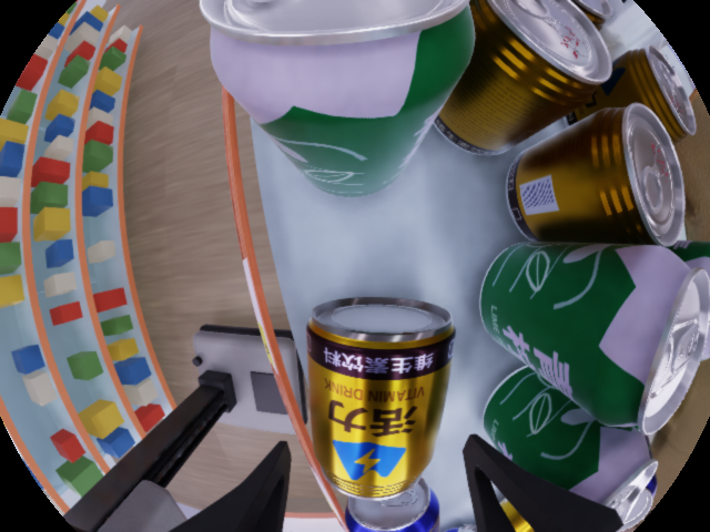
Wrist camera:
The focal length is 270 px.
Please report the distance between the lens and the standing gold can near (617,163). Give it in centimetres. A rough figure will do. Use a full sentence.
The depth at the standing gold can near (617,163) is 5 centimeters.
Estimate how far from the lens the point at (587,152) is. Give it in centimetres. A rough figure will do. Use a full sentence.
Measured from the camera, the point at (587,152) is 7 centimeters away.
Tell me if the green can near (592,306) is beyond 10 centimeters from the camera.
No
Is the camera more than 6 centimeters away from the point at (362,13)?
No
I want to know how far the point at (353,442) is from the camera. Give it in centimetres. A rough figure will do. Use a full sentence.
The camera is separated from the point at (353,442) by 9 centimeters.
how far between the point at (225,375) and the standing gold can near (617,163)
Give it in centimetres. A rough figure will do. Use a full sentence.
As the crow flies, the point at (225,375) to the standing gold can near (617,163) is 118 centimeters.
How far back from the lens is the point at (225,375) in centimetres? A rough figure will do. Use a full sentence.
The point at (225,375) has a depth from the camera of 94 centimeters.
